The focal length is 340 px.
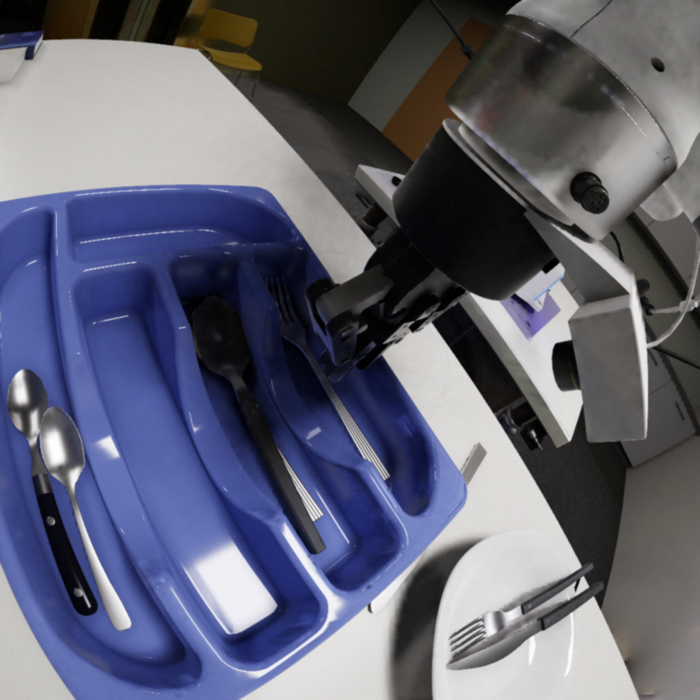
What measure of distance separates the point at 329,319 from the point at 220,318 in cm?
13.5

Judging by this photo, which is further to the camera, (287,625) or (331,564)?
(331,564)

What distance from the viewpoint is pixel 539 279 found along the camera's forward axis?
0.522 meters

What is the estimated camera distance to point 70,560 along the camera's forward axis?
0.111 meters

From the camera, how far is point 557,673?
180 mm

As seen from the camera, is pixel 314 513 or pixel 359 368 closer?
pixel 314 513

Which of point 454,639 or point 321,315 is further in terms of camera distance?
point 454,639

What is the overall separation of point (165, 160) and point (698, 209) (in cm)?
49.6

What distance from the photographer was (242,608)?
15.3 centimetres

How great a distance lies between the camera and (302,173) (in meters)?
0.480

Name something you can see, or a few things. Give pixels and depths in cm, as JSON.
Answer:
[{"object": "knife", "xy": [544, 622], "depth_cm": 20.5}, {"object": "small spoon", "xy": [53, 424], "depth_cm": 14.3}, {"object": "black-handled teaspoon", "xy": [27, 409], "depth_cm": 14.1}, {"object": "ribbed fork", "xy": [299, 338], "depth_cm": 28.8}]

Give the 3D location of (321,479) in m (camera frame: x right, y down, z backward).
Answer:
(-0.020, 0.089, -0.225)

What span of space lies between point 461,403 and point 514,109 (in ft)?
1.070

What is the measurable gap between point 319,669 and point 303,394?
202 millimetres

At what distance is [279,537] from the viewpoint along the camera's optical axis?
15.3 centimetres

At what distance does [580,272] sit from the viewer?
8.8 centimetres

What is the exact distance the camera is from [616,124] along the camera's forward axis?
62mm

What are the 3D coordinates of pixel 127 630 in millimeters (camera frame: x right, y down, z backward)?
(-118, 149, -111)
